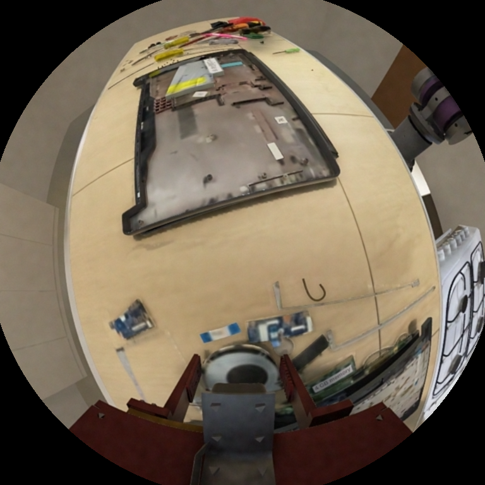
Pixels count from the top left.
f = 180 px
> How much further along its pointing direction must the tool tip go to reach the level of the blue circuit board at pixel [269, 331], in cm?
About 2.0 cm
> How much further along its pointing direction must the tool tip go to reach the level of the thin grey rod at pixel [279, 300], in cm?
About 2.6 cm
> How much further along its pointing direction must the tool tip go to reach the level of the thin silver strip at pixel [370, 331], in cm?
About 1.6 cm
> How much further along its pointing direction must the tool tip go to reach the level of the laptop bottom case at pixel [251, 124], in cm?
About 4.7 cm
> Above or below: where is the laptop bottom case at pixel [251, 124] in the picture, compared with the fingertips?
Above
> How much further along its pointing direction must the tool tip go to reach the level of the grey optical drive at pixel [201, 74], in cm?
About 5.7 cm
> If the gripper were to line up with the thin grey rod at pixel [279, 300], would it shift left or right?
Right
